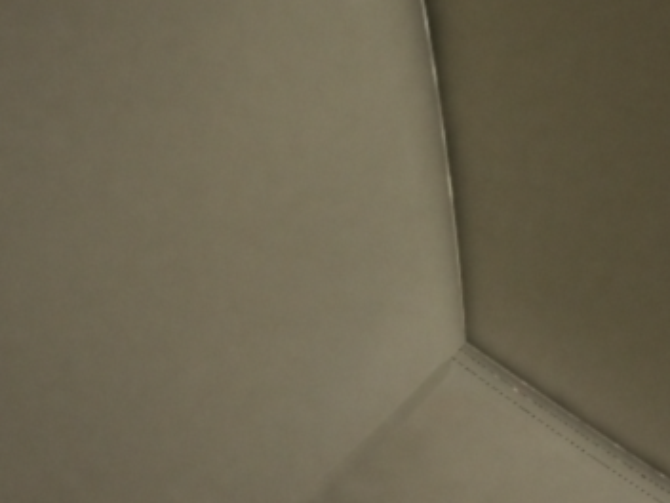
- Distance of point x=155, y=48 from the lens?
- Approx. 0.118 meters.
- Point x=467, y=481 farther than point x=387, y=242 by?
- Approx. 0.071 meters.
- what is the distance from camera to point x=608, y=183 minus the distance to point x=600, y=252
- Approx. -0.028 meters.
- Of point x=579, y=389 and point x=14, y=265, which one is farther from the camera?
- Point x=579, y=389.
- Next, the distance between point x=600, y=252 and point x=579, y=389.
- Approx. 0.141 meters.
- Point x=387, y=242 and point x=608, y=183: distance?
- Approx. 0.113 meters.
